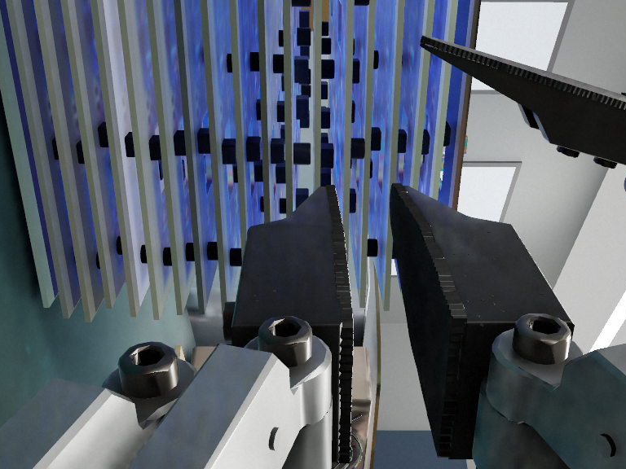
From the viewpoint of this photo, pixel x=305, y=181 is 47.9 centimetres away.
From the lens, pixel x=334, y=190 is about 12.5 centimetres away.
In this image, the depth of pixel x=349, y=320 is roughly 7.6 centimetres.
Measured point to point, pixel x=416, y=103 and pixel x=349, y=320 are 12.3 centimetres apart.
The scene depth at pixel x=426, y=159 is 21.1 centimetres.
Judging by eye, pixel x=130, y=138 is 19.1 centimetres from the camera.
